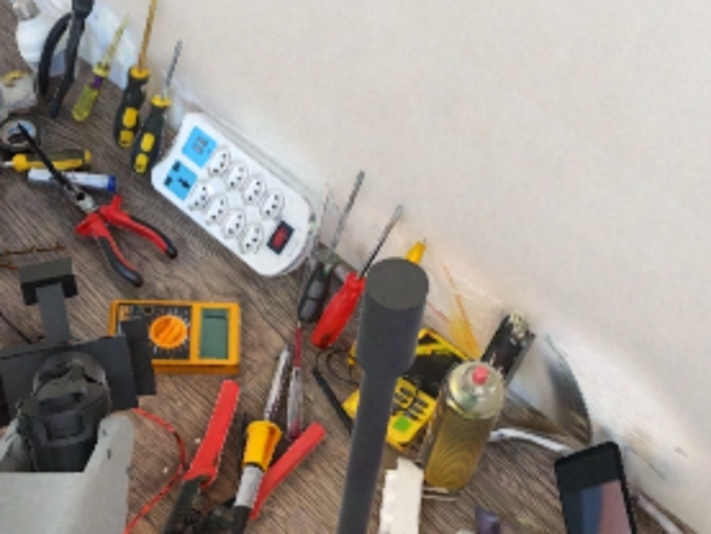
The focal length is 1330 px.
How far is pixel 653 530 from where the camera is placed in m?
1.278

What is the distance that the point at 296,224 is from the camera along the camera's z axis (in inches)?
53.61

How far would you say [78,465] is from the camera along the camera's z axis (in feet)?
3.261

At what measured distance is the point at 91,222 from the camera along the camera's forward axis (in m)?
1.399

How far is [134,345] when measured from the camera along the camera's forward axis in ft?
3.801

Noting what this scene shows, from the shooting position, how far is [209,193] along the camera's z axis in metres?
1.399

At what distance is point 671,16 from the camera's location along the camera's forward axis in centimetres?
87.5

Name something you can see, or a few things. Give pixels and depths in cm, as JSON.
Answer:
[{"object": "soldering iron", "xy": [257, 455], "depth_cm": 125.9}, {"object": "black handled pliers", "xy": [73, 47], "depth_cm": 143.8}]

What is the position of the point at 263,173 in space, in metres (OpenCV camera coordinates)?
(-0.094, -0.097, 1.375)

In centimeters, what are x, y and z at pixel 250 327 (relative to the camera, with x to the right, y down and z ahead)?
(-10.6, 6.0, 137.3)

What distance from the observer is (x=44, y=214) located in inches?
56.37

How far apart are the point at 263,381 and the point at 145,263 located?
0.607ft
